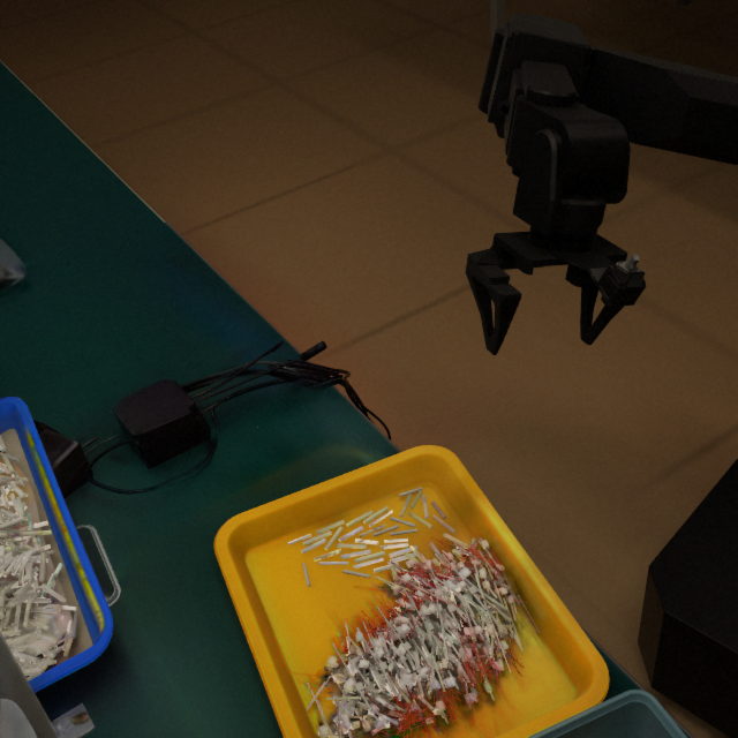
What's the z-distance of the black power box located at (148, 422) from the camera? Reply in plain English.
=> The black power box located at (148, 422) lies at roughly 1032 mm from the camera.
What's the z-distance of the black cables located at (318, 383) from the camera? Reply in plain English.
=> The black cables located at (318, 383) lies at roughly 1111 mm from the camera.
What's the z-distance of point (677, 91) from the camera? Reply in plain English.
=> Point (677, 91) lies at roughly 1006 mm from the camera.
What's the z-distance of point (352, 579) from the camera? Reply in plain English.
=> Point (352, 579) lies at roughly 898 mm from the camera.
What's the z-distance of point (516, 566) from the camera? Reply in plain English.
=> Point (516, 566) lies at roughly 859 mm from the camera.
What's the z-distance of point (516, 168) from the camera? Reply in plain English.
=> Point (516, 168) lies at roughly 821 mm from the camera.
